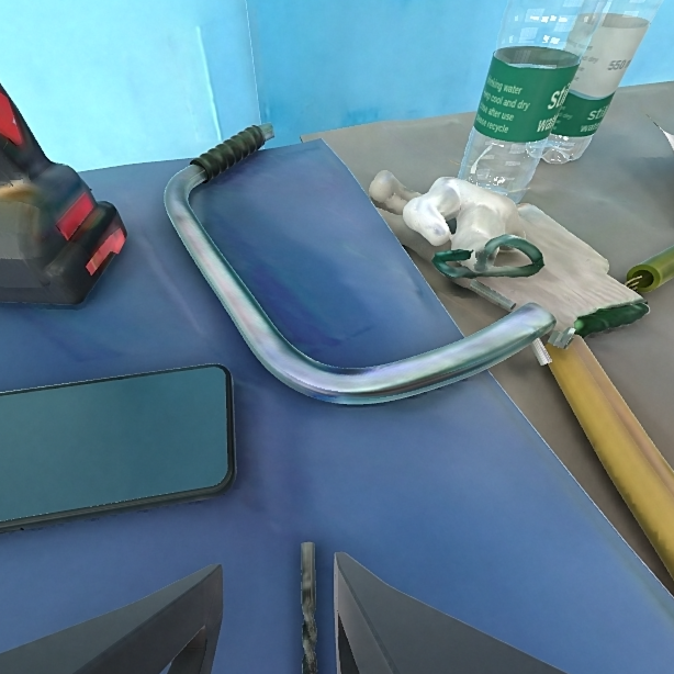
The z-distance from the camera to point column 164, row 295 is 26.6 cm.
Of the cordless drill seen at column 48, row 222 and point column 584, row 105, the one with the larger depth is point column 584, row 105.
The distance of the clear water bottle seen at column 549, row 31 from the phone seen at column 181, row 426 is about 33.7 cm.
The crumpled white glove seen at column 484, row 237 is more remote from the camera than the phone seen at column 181, row 426 by 7.9 cm.
Of the pair point column 590, row 462 and point column 397, row 229, the one farther out is point column 397, row 229.
The clear water bottle seen at column 549, row 31 lies at roughly 27.3 cm from the camera.
Comparing point column 62, row 445 and the long green bamboo pole seen at column 663, row 262, the more distant object is the long green bamboo pole seen at column 663, row 262.
Of point column 165, row 430 and point column 547, row 249, the camera is farther from point column 547, row 249.
